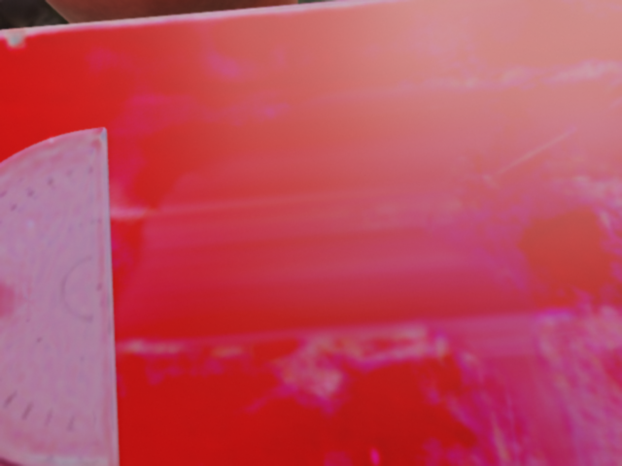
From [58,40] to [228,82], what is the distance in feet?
0.198

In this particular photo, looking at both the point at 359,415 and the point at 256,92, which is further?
the point at 256,92

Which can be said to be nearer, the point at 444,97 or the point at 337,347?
the point at 337,347

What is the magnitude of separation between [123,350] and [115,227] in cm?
3.7

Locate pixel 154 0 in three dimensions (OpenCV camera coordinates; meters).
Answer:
(-0.140, -0.208, 0.593)

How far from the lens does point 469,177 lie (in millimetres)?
201

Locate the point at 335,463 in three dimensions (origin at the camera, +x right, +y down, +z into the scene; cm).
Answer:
(0.7, 6.1, 17.5)

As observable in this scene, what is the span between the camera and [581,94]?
0.208 metres

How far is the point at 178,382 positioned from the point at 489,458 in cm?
8.6

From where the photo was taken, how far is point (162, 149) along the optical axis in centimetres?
20.7

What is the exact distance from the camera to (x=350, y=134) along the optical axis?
20.7 cm

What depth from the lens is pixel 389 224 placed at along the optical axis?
0.645 ft

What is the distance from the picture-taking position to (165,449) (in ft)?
0.584

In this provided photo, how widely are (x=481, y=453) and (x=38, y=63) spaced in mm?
182

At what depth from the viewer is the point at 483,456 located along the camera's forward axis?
17.5cm

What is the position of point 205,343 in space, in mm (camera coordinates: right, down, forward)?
(-30, 31, 187)

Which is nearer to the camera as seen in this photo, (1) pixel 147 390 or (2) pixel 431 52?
(1) pixel 147 390

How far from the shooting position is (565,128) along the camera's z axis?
0.672ft

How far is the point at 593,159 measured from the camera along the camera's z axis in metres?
0.201

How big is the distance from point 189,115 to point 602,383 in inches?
5.69

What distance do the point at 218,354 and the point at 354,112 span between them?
0.281ft
